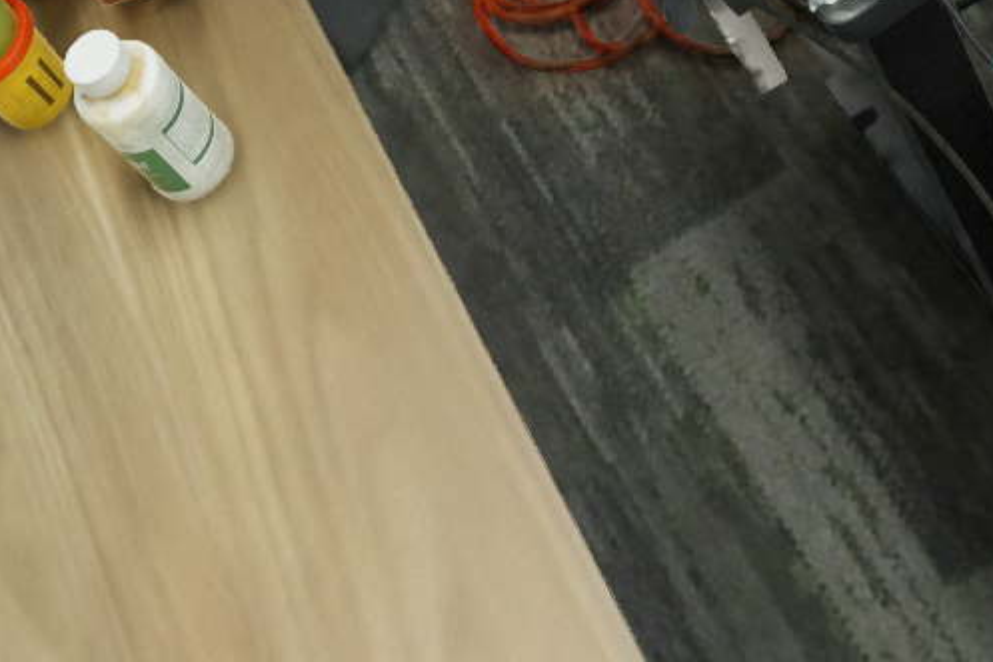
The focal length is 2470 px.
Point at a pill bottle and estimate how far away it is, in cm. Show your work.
Pixel: (142, 133)
Edge pixels: (124, 157), (191, 90)
Apparent size = √((191 - 124)² + (157 - 90)²) = 95 px
Real size ≈ 4.2 cm
Distance from the camera = focal length × real size / apparent size = 2470 × 4.2 / 95 = 109.2 cm
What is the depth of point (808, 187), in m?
2.200
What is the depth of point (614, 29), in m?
2.386
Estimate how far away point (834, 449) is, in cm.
206.0
